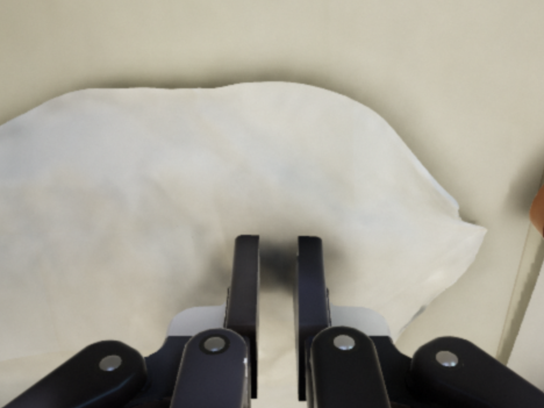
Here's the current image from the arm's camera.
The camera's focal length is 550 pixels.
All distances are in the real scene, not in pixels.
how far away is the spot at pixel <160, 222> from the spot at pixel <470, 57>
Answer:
Roughly 0.087 m
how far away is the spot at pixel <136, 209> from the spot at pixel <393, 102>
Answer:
Roughly 0.070 m
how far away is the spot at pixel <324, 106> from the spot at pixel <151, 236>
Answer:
Roughly 0.054 m
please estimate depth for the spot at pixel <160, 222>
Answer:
Roughly 0.140 m
